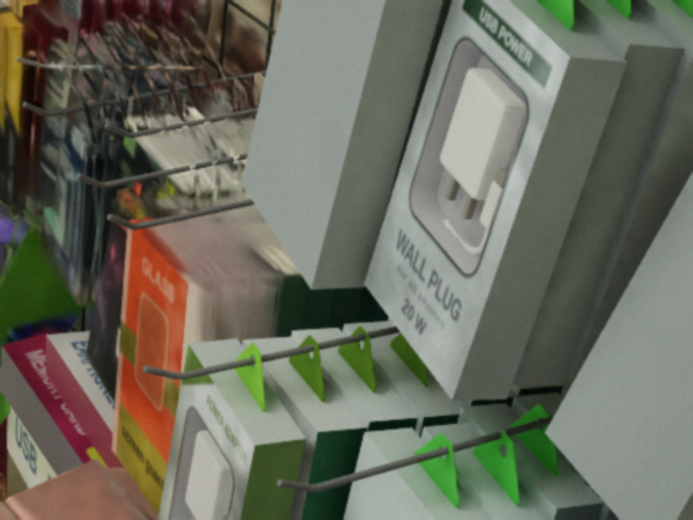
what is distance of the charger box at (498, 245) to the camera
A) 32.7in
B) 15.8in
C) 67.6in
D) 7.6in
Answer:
A
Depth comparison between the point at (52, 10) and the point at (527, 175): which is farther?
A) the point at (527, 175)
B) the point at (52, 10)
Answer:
B
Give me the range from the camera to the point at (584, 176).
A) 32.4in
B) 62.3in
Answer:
A
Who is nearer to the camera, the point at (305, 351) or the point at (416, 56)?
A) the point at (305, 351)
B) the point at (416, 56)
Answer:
B
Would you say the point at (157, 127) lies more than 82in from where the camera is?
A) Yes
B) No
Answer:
B
